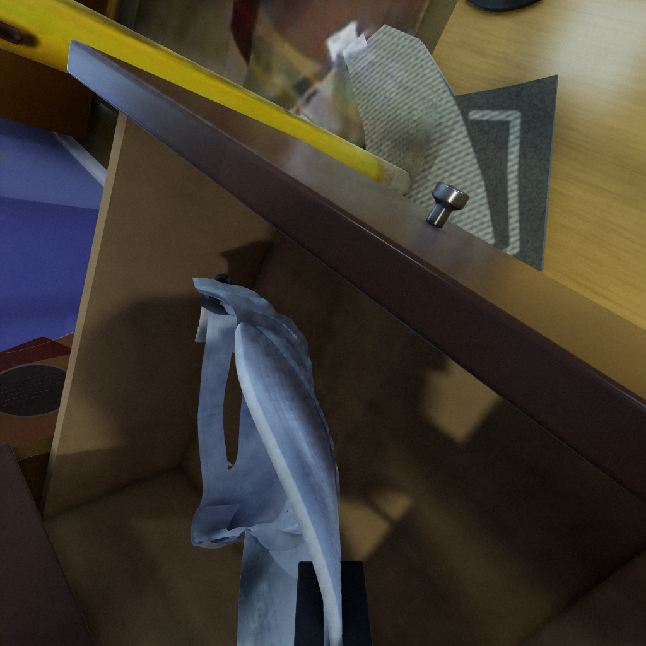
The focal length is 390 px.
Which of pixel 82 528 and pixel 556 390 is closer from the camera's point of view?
pixel 556 390

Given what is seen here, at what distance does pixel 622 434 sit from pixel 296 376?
120mm

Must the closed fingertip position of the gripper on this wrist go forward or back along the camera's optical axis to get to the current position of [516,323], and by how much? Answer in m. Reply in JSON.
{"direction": "back", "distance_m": 0.040}

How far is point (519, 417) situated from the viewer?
225mm

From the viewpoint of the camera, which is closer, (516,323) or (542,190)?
(516,323)

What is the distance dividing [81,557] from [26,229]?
4.655 feet

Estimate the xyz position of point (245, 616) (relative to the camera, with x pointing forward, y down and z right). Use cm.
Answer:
(18.0, 13.7, -3.6)

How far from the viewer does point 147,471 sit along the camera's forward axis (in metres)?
0.41

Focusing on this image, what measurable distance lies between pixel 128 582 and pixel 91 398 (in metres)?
0.17

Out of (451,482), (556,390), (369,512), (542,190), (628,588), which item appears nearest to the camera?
(556,390)

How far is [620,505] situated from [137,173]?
31.8 centimetres

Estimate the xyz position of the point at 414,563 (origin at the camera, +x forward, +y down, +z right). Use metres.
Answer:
(0.275, 0.172, 0.065)

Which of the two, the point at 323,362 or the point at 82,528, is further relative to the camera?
the point at 82,528

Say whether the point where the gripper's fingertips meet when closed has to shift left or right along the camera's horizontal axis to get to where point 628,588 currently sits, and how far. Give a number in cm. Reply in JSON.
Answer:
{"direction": "right", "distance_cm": 14.2}

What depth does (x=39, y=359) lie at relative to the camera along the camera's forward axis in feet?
2.36

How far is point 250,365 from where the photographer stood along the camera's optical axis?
0.12m

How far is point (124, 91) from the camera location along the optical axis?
0.16 meters

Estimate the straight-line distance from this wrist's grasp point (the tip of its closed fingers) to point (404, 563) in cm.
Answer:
19.5

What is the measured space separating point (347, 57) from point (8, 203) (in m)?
1.34

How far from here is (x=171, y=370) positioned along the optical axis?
34.6 centimetres

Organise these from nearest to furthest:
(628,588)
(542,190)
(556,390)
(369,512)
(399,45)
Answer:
(556,390)
(628,588)
(369,512)
(542,190)
(399,45)

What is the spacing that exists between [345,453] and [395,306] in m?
0.24

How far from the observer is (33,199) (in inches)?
61.71

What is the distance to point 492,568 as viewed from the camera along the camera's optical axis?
0.792 ft

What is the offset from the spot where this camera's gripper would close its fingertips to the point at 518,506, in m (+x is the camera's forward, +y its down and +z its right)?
(0.111, 0.027, 0.114)

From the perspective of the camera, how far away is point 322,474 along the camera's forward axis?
122mm

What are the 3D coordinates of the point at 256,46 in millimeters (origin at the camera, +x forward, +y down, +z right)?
(1399, -1000, -241)
